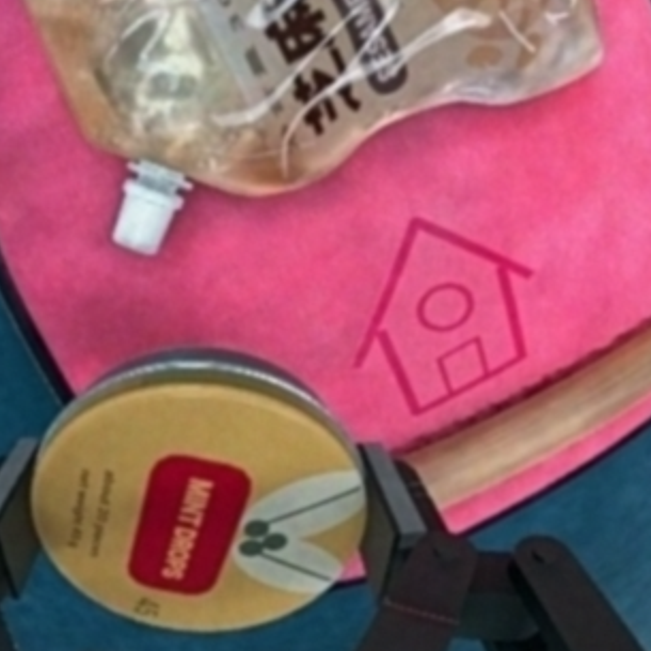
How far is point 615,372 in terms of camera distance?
0.190m

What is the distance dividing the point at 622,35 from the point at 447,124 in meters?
0.093

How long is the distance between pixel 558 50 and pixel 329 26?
0.080 m

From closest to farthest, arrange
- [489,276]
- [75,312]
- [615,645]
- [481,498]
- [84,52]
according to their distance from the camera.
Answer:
[615,645] < [84,52] < [75,312] < [489,276] < [481,498]

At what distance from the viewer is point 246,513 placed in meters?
0.106

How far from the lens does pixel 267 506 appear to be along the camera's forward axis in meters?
0.106

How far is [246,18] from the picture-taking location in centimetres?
11.9

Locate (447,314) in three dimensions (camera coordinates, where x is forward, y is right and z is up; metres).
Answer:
(0.185, 0.044, 0.003)

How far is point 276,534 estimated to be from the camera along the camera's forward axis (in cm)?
11.0

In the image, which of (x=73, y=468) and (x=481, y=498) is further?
(x=481, y=498)

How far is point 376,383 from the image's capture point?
0.619 feet

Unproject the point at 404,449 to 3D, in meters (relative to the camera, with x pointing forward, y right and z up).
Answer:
(0.202, 0.032, -0.049)

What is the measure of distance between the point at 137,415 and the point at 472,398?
141 mm

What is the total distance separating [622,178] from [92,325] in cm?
20.7

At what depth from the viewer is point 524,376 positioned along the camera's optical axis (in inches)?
7.95

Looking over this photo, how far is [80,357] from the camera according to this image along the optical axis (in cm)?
16.5

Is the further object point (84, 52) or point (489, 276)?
point (489, 276)

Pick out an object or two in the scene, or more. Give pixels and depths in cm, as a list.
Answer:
- brown wooden stick (515,453): 18.4 cm
